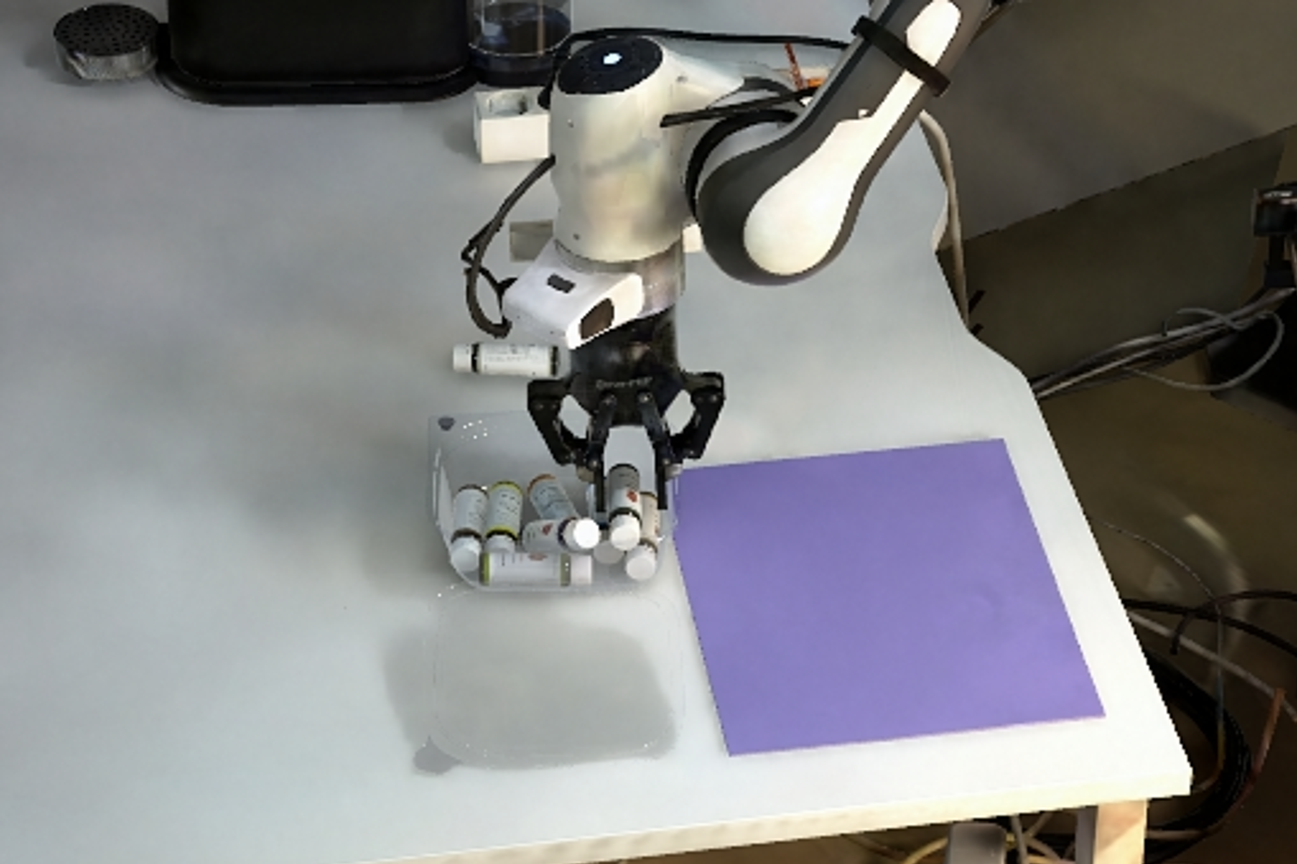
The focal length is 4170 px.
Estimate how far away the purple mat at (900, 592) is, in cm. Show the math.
Physical size ≈ 25.8 cm
Endpoints: (693, 614), (1054, 576)
Apparent size = √((1054 − 693)² + (614 − 576)²) = 363 px
Distance from the camera = focal length × physical size ÷ apparent size = 4170 × 25.8 ÷ 363 = 296.4 cm
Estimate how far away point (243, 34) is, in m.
3.415
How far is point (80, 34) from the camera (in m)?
3.458
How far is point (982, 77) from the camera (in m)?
3.993
